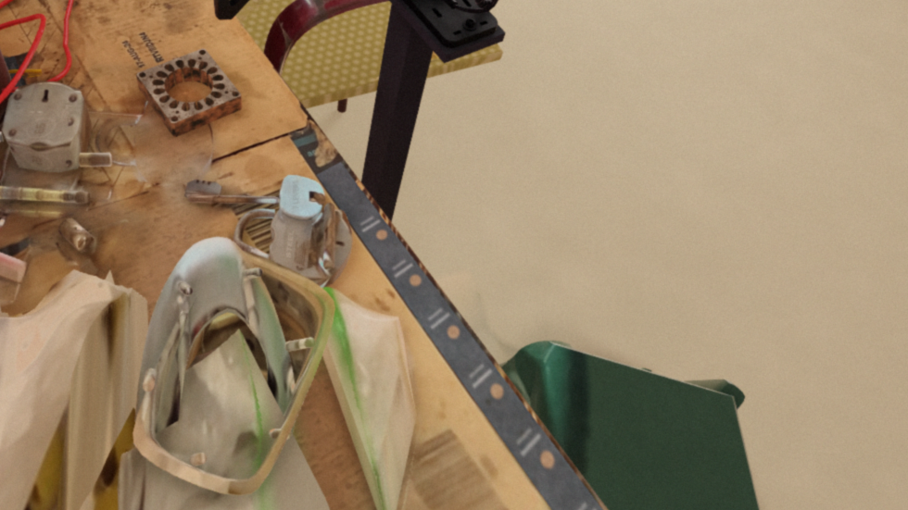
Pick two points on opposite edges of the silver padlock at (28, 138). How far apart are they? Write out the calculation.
Real span: about 7.5 cm
Edge pixels: (22, 86), (32, 169)
Span in pixels = sqrt((32 - 22)^2 + (169 - 86)^2) = 84 px
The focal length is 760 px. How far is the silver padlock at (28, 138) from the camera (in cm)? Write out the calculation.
Distance from the camera = focal length * real span / span in pixels = 760 * 7.5 / 84 = 67.9 cm
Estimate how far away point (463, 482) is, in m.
0.570
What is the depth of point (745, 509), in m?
0.938
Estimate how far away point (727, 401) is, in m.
1.015
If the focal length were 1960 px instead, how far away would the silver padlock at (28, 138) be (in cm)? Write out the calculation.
Distance from the camera = focal length * real span / span in pixels = 1960 * 7.5 / 84 = 175.0 cm
